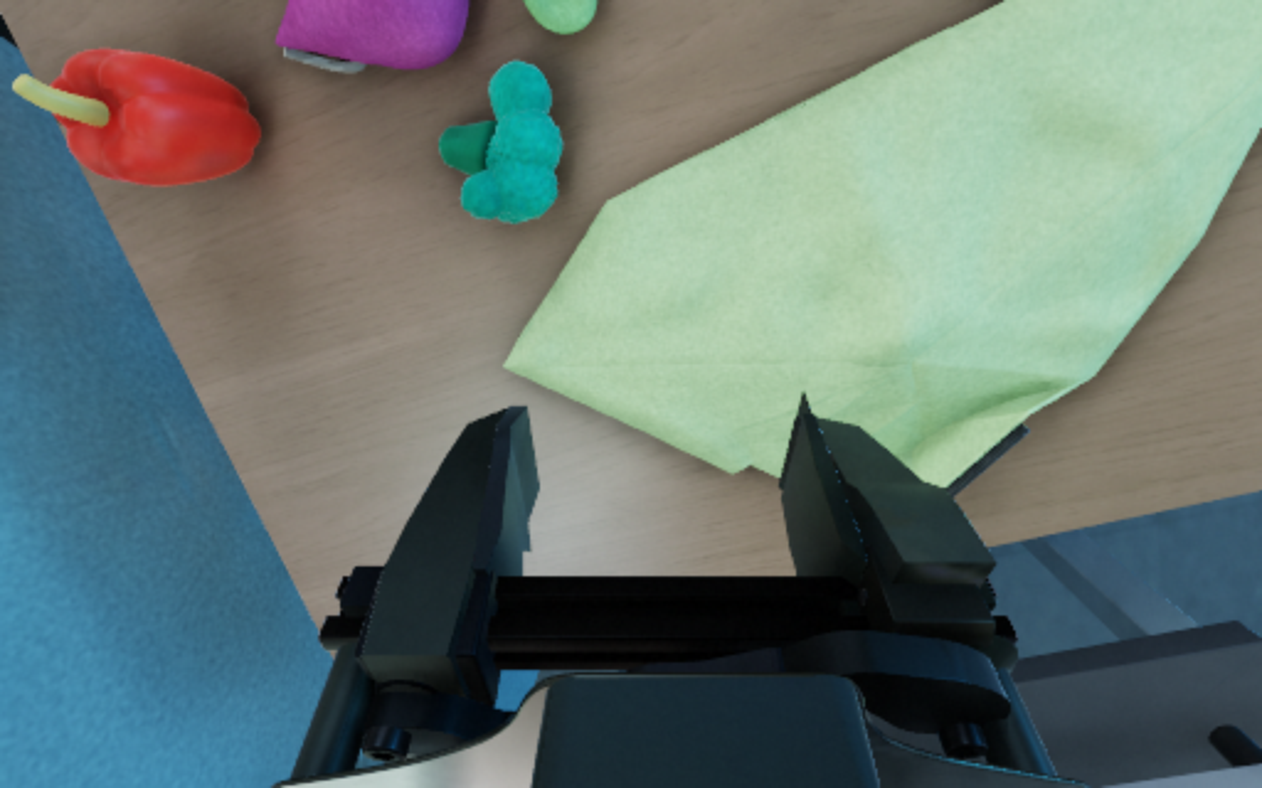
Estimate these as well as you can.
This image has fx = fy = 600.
The width across the red bell pepper toy at 129,104 works out to 0.05 metres.
The green broccoli toy at 504,166 and the red bell pepper toy at 129,104 sit about 0.13 metres from each other.
